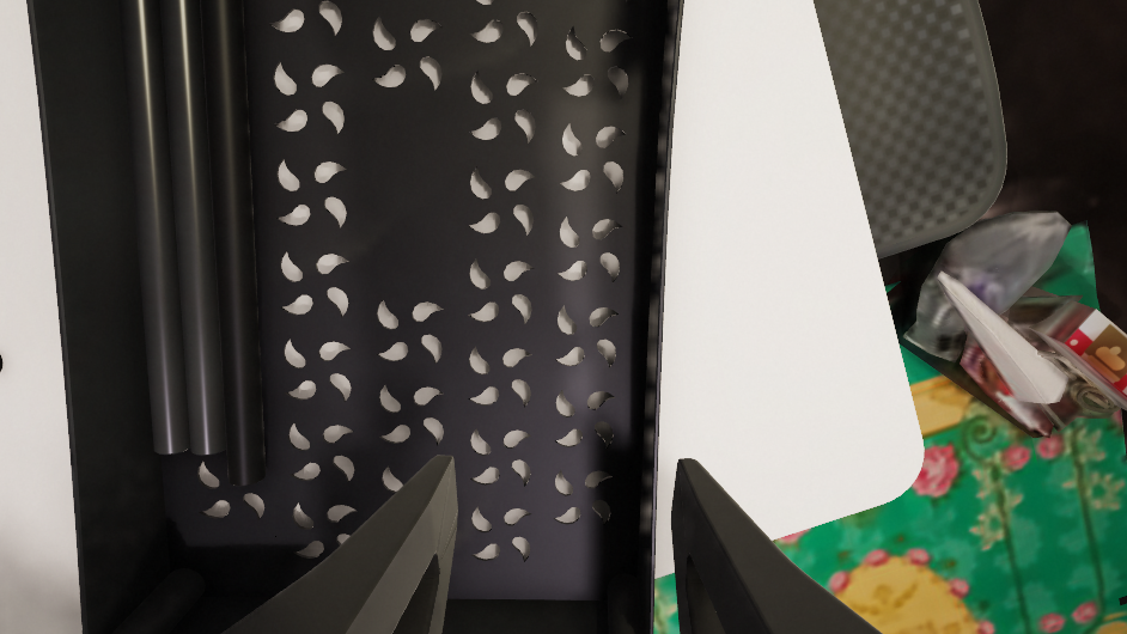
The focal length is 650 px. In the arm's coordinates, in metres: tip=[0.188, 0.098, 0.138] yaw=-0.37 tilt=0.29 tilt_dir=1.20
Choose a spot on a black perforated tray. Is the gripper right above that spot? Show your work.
Black perforated tray: pixel (178, 572)
Going straight down, the gripper lands at: (572, 302)
Offset right in the picture ~ -0.154 m
Offset up in the picture ~ -0.112 m
Picture right, in the arm's axes = (cos(yaw), sin(yaw)) = (cos(-0.37), sin(-0.37)) = (0.932, -0.362)
Picture up, in the arm's axes = (-sin(yaw), cos(yaw)) = (0.362, 0.932)
Move = offset right * picture right + offset up * picture up = -0.154 * (0.932, -0.362) + (-0.112) * (0.362, 0.932) = (-0.184, -0.049) m
Target = tip + move = (0.188, 0.098) + (-0.184, -0.049) = (0.004, 0.049) m
Distance to move = sqrt((-0.184)**2 + (-0.049)**2) = 0.190 m
Lined up (within 0.02 m)? 0.190 >= 0.02, so no
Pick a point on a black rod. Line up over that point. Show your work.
Black rod: pixel (235, 328)
Going straight down, the gripper lands at: (572, 302)
Offset right in the picture ~ -0.121 m
Offset up in the picture ~ -0.009 m
Picture right, in the arm's axes = (cos(yaw), sin(yaw)) = (cos(-0.37), sin(-0.37)) = (0.932, -0.362)
Picture up, in the arm's axes = (-sin(yaw), cos(yaw)) = (0.362, 0.932)
Move = offset right * picture right + offset up * picture up = -0.121 * (0.932, -0.362) + (-0.009) * (0.362, 0.932) = (-0.116, 0.035) m
Target = tip + move = (0.188, 0.098) + (-0.116, 0.035) = (0.072, 0.133) m
Distance to move = sqrt((-0.116)**2 + 0.035**2) = 0.121 m
Lined up before moving (within 0.02 m)? 0.121 >= 0.02, so no
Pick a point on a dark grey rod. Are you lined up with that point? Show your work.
Dark grey rod: pixel (200, 291)
Going straight down, the gripper lands at: (572, 302)
Offset right in the picture ~ -0.132 m
Offset up in the picture ~ 0.003 m
Picture right, in the arm's axes = (cos(yaw), sin(yaw)) = (cos(-0.37), sin(-0.37)) = (0.932, -0.362)
Picture up, in the arm's axes = (-sin(yaw), cos(yaw)) = (0.362, 0.932)
Move = offset right * picture right + offset up * picture up = -0.132 * (0.932, -0.362) + 0.003 * (0.362, 0.932) = (-0.122, 0.051) m
Target = tip + move = (0.188, 0.098) + (-0.122, 0.051) = (0.066, 0.149) m
Distance to move = sqrt((-0.122)**2 + 0.051**2) = 0.132 m
Lined up (within 0.02 m)? 0.132 >= 0.02, so no
